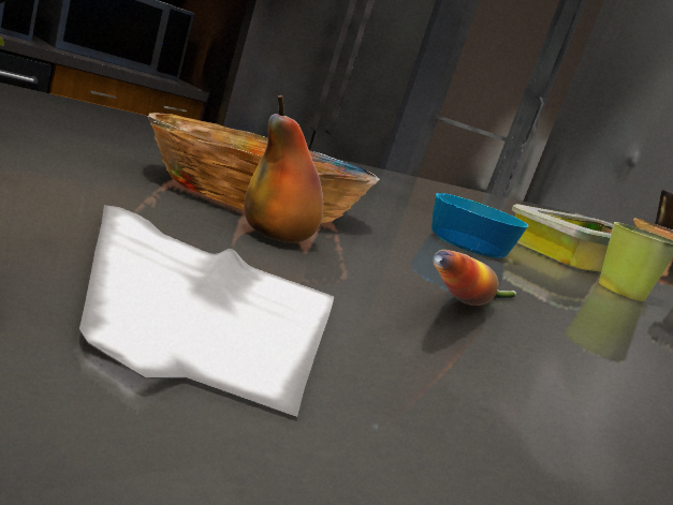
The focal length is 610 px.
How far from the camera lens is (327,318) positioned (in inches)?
14.73

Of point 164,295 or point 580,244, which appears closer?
point 164,295

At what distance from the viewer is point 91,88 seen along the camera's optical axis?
94.04 inches

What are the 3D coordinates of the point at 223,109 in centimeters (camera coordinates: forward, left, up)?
(254.1, 46.8, 59.1)

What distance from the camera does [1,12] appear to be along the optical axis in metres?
2.253

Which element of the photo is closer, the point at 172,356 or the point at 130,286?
the point at 172,356

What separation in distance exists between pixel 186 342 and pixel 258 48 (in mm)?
2384

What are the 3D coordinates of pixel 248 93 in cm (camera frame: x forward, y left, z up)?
(254.3, 36.6, 65.9)

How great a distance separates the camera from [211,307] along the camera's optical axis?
1.074ft

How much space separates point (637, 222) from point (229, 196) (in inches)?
47.09

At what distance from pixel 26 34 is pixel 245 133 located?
2083 millimetres

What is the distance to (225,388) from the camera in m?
0.260

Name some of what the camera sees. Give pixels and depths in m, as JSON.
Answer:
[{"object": "blue bowl", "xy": [464, 225], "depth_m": 0.705}, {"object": "folded white napkin", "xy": [184, 301], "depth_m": 0.322}, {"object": "orange-brown pear-shaped produce", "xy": [293, 198], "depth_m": 0.482}, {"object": "green cup", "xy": [624, 257], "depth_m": 0.751}, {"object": "multicoloured tapered vegetable", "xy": [477, 285], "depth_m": 0.436}, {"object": "wicker basket", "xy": [203, 151], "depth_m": 0.541}]

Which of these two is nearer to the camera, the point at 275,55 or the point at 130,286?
the point at 130,286

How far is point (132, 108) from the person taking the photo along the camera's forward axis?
8.256 ft

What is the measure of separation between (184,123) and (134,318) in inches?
15.30

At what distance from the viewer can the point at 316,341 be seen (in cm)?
33.7

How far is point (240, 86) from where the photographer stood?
2.511 metres
